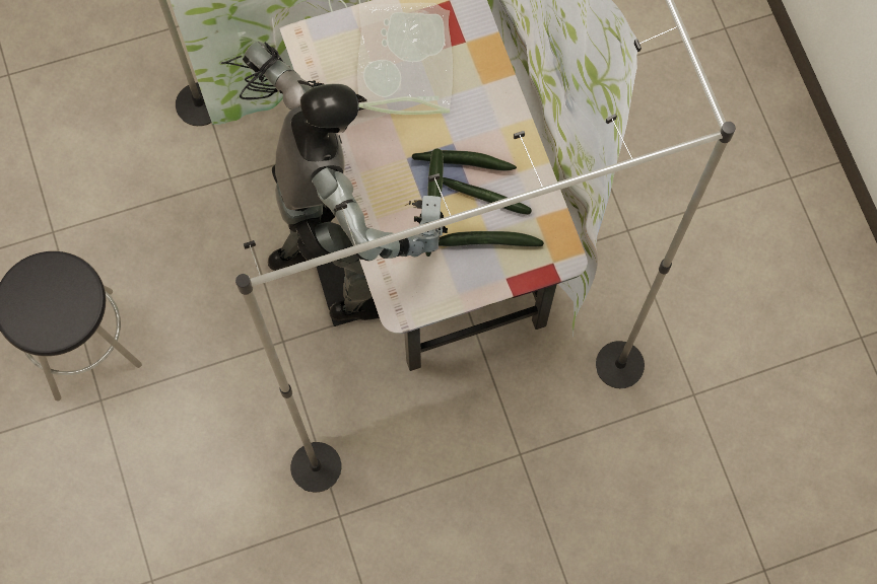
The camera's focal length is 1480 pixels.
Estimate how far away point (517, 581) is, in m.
4.597
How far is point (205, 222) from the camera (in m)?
4.901
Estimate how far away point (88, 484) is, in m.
4.616
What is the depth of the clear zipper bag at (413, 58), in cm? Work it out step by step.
Physical size ≈ 27.1 cm
Endpoints: (358, 58), (452, 58)
Apparent size = 452 - 358 = 94 px
Distance = focal length * physical size / apparent size = 1480 * 27.1 / 94 = 426.7 cm
